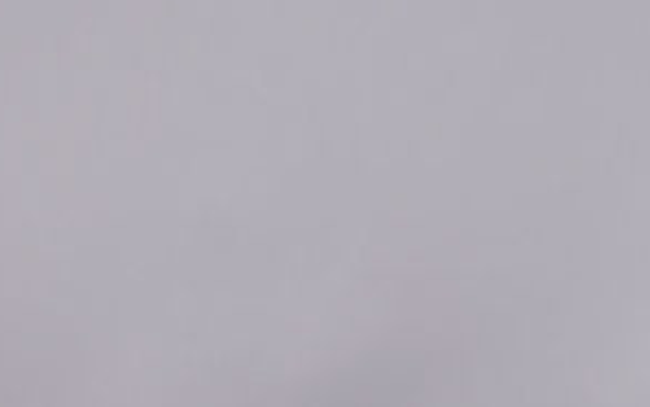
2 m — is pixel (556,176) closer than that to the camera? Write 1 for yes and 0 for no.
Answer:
1
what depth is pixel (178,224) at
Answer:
Depth: 1.52 m.
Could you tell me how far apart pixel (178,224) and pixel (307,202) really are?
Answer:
I'd say 0.10 m.
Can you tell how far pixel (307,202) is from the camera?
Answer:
The camera is 1.56 m from pixel (307,202).
